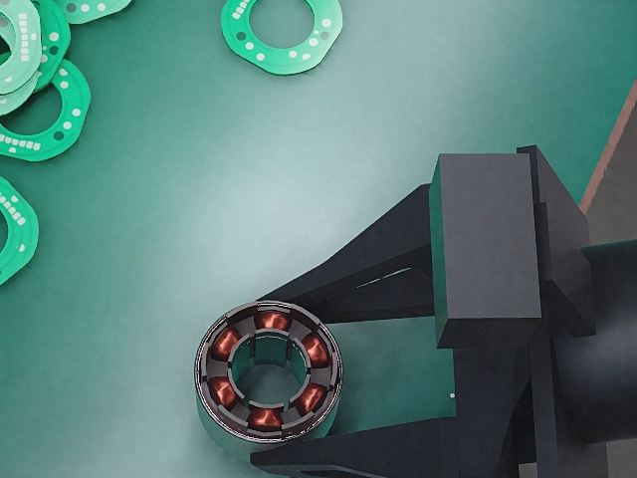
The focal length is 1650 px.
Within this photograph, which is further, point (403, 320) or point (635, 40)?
point (635, 40)

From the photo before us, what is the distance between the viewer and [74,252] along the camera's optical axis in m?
0.551

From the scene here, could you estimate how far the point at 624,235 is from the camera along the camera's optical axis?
136.8cm

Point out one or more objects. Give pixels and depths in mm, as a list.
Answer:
- green ring circuit board (325, 33): 583 mm
- copper wound silver stator (283, 322): 501 mm

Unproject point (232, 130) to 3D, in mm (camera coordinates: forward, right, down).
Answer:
(570, -30, -37)

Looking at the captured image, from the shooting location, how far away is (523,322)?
38.9 centimetres

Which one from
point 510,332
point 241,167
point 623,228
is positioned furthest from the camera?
point 623,228

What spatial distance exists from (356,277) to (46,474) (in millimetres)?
121

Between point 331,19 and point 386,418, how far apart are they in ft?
0.477

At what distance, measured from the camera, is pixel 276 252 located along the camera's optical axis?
21.87 inches

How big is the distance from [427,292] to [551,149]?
0.282ft

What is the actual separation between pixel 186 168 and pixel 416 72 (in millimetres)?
89

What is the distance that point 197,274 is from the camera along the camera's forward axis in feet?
1.808

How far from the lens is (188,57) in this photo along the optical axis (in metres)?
0.579

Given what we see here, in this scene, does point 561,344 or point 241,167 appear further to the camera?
point 241,167

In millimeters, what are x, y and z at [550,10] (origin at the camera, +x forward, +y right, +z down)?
(594, 84, -82)

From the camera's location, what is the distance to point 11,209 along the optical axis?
1.809 feet

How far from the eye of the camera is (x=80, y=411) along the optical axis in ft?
1.746
